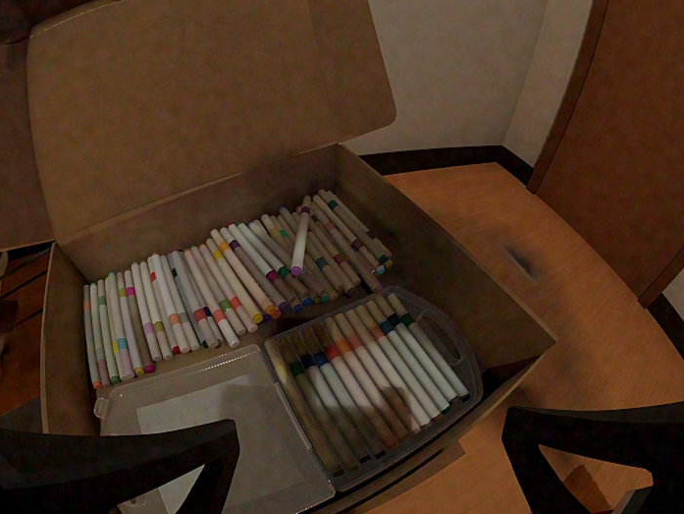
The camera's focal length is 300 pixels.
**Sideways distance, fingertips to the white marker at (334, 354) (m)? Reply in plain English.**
The TCP must translate sideways to align with the white marker at (334, 354), by 0.021m to the left.

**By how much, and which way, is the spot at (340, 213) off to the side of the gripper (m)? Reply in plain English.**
The left/right gap between the gripper fingers and the spot at (340, 213) measures 0.019m to the left.

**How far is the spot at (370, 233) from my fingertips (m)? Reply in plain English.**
Straight-line range from the fingertips to the spot at (370, 233): 0.249m.

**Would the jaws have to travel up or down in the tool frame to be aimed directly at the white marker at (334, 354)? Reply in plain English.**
For pointing at the white marker at (334, 354), the required vertical shift in the gripper's frame is down.

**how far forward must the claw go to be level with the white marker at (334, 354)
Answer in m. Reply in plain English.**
In the gripper's forward direction, the gap from the tips to the white marker at (334, 354) measures 0.158m.

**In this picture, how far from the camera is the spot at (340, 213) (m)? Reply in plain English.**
Looking through the camera, the spot at (340, 213) is about 0.330m away.

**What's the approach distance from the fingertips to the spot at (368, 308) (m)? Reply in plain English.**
Measured along the approach axis, the fingertips are short of the spot at (368, 308) by 0.199m.

